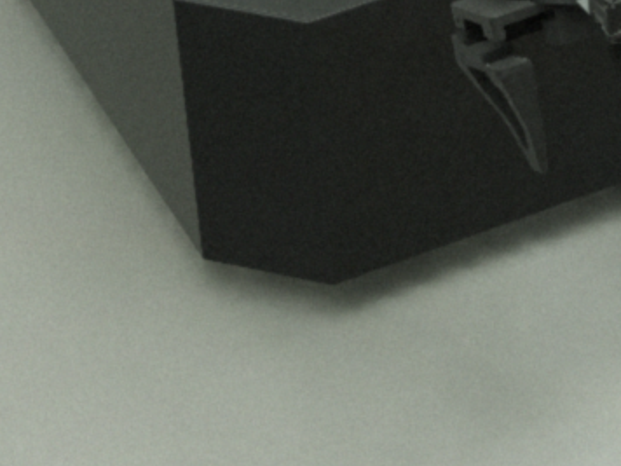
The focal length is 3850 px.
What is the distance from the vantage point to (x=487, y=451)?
91.55 inches

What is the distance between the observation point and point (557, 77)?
7.783 ft

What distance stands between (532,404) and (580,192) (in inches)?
6.32

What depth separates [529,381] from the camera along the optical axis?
2368 millimetres

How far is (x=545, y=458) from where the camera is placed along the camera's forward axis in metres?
2.318

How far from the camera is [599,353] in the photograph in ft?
7.818

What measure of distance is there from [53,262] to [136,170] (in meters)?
0.102

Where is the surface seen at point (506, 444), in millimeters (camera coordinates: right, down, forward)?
(118, 127, 2329)

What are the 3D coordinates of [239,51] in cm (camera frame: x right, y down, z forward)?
(-4.2, -10.8, 229.6)

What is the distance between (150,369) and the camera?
2399 mm

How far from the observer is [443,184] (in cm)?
238.6

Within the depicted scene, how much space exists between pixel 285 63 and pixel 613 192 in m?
0.304

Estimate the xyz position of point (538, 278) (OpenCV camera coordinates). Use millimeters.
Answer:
(144, 29, 2438)

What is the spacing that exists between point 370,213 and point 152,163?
0.552 feet

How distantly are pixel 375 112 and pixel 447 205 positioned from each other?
10.2 cm

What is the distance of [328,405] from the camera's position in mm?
2364

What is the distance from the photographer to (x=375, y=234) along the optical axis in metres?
2.387

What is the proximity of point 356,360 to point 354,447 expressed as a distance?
77 mm
